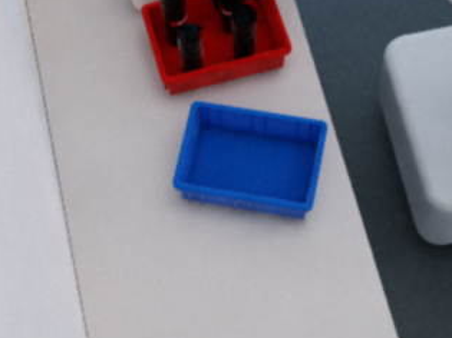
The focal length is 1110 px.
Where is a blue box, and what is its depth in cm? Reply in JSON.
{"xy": [260, 178], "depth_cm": 198.0}
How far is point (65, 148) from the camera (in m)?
2.038
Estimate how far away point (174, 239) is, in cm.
194.8
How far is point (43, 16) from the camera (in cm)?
216.0
